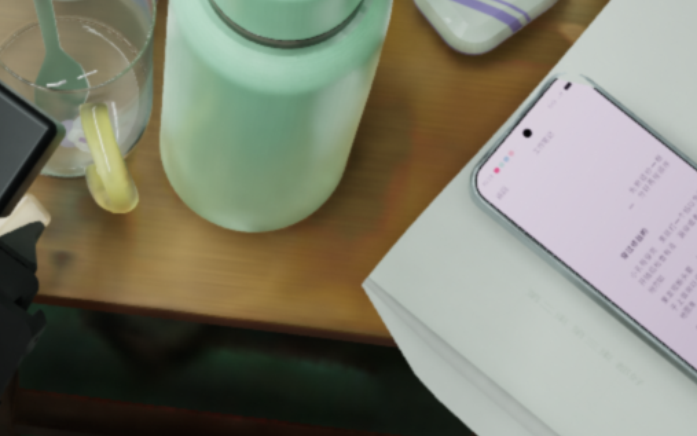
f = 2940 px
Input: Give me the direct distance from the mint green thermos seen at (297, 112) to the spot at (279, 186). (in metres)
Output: About 0.09 m
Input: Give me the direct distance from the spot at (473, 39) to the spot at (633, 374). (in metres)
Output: About 0.16 m
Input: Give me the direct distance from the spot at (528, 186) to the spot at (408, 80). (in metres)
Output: About 0.07 m
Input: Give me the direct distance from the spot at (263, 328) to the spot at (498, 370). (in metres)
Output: About 0.10 m
